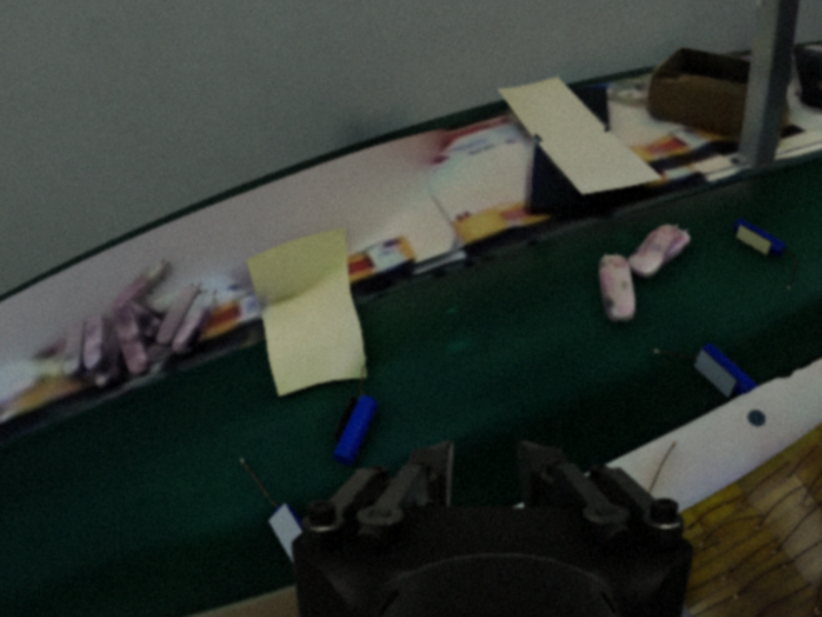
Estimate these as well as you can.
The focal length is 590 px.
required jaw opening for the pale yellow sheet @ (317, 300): 10 centimeters
